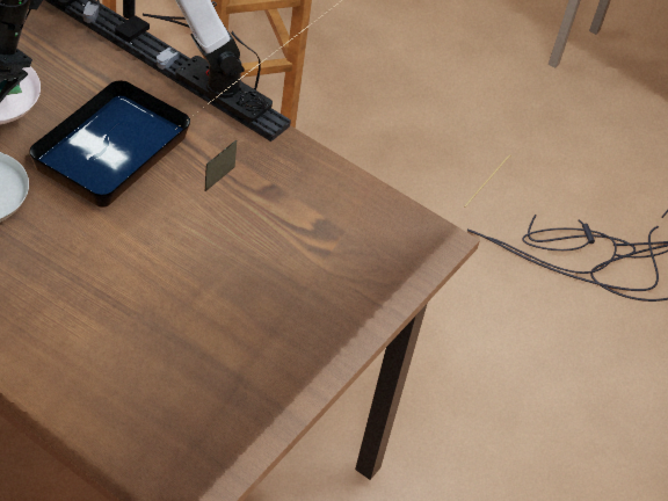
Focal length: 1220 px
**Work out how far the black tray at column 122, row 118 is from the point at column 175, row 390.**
about 2.1 ft

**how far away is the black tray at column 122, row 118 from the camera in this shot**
about 7.6 ft

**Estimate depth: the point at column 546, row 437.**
about 9.5 ft

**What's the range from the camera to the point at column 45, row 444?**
about 6.1 ft

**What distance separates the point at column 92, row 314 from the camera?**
about 6.7 ft

